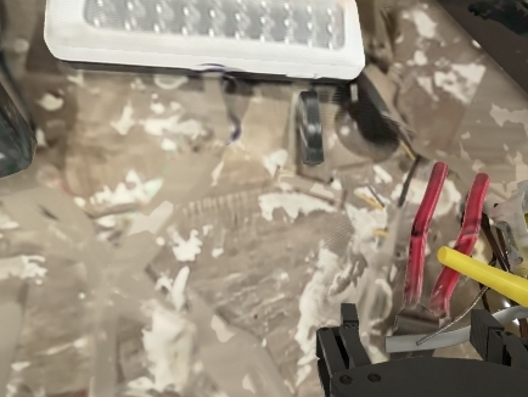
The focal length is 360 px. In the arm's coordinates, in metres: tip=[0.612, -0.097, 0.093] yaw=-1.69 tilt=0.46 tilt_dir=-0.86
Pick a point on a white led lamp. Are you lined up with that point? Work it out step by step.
White led lamp: at (122, 11)
Going straight down, the gripper lands at: (334, 303)
Gap right in the image: about -0.189 m
Gap up in the image: about 0.206 m
Image right, in the arm's axes = (cos(yaw), sin(yaw)) = (cos(-1.69), sin(-1.69)) = (-0.119, -0.993)
Image up, in the arm's axes = (-sin(yaw), cos(yaw)) = (0.993, -0.119)
Move = gap right * image right + gap up * image up = -0.189 * (-0.119, -0.993) + 0.206 * (0.993, -0.119) = (0.227, 0.163) m
Goal = tip + move = (0.612, -0.097) + (0.227, 0.163) = (0.839, 0.066) m
Distance to move = sqrt(0.227^2 + 0.163^2) = 0.279 m
Lined up (within 0.02 m)? 0.279 >= 0.02, so no
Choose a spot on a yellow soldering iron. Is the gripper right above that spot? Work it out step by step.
Yellow soldering iron: at (522, 291)
Going straight down, the gripper lands at: (334, 303)
Gap right in the image: about 0.143 m
Gap up in the image: about 0.016 m
Image right, in the arm's axes = (cos(yaw), sin(yaw)) = (cos(-1.69), sin(-1.69)) = (-0.119, -0.993)
Image up, in the arm's axes = (-sin(yaw), cos(yaw)) = (0.993, -0.119)
Move = gap right * image right + gap up * image up = 0.143 * (-0.119, -0.993) + 0.016 * (0.993, -0.119) = (-0.001, -0.144) m
Goal = tip + move = (0.612, -0.097) + (-0.001, -0.144) = (0.611, -0.241) m
Distance to move = sqrt((-0.001)^2 + (-0.144)^2) = 0.144 m
Lined up (within 0.02 m)? 0.144 >= 0.02, so no
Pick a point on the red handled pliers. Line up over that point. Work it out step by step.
Red handled pliers: at (421, 316)
Going straight down, the gripper lands at: (334, 303)
Gap right in the image: about 0.069 m
Gap up in the image: about -0.007 m
Image right, in the arm's axes = (cos(yaw), sin(yaw)) = (cos(-1.69), sin(-1.69)) = (-0.119, -0.993)
Image up, in the arm's axes = (-sin(yaw), cos(yaw)) = (0.993, -0.119)
Move = gap right * image right + gap up * image up = 0.069 * (-0.119, -0.993) + (-0.007) * (0.993, -0.119) = (-0.015, -0.068) m
Goal = tip + move = (0.612, -0.097) + (-0.015, -0.068) = (0.597, -0.165) m
Distance to move = sqrt((-0.015)^2 + (-0.068)^2) = 0.070 m
Already lined up (within 0.02 m)? 0.070 >= 0.02, so no
